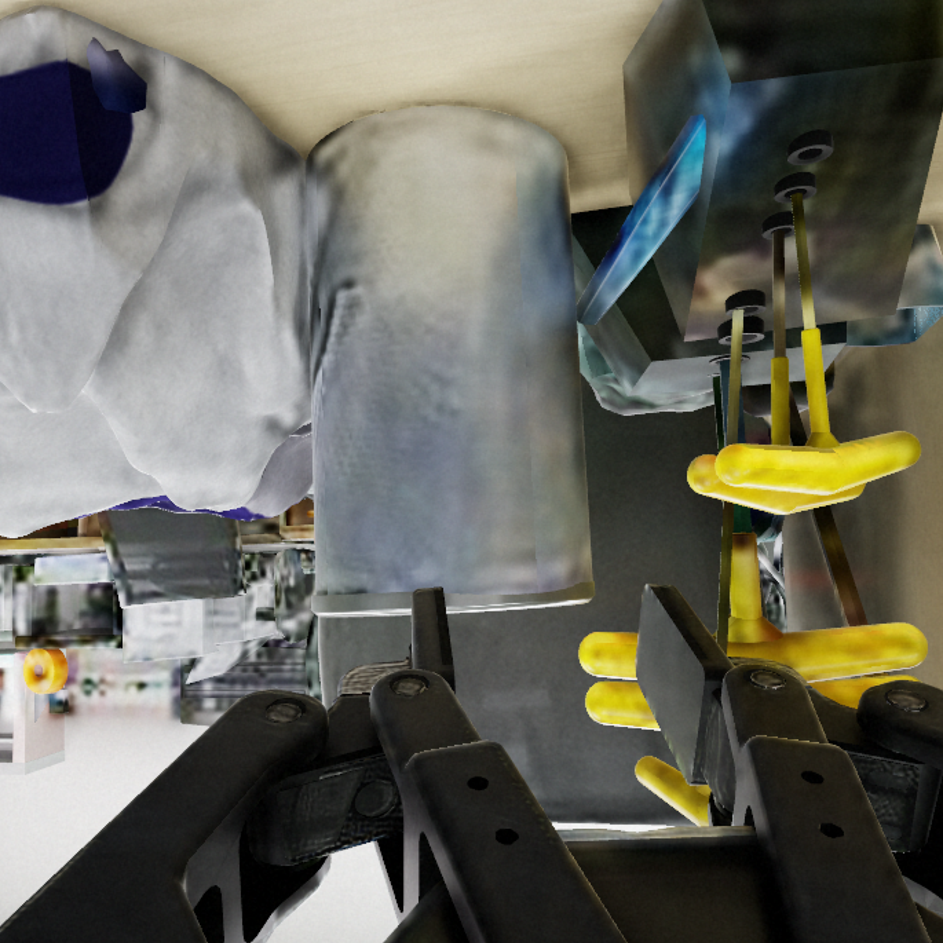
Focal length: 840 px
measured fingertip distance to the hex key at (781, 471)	8.9 cm
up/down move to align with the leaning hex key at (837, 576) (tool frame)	7.4 cm down
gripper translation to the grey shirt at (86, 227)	10.6 cm to the left, 7.8 cm up, 6.5 cm forward
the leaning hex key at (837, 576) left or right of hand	right
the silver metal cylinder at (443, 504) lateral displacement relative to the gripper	1.6 cm to the left
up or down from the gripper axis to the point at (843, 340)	up
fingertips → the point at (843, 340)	20.7 cm
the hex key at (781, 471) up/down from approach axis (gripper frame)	1.7 cm up
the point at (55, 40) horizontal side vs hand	left
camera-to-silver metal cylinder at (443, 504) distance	24.3 cm
